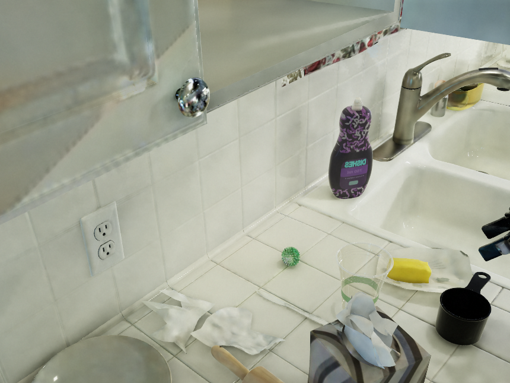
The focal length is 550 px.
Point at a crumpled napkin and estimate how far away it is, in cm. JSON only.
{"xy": [186, 322], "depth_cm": 94.6}
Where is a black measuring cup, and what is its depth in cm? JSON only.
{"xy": [463, 327], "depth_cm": 85.7}
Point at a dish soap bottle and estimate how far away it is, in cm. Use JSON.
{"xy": [355, 152], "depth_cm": 119.1}
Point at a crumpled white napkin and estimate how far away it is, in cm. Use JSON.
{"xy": [222, 328], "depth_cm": 93.7}
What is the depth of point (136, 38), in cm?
41.9
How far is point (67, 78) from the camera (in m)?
0.385
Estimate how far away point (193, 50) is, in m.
0.456
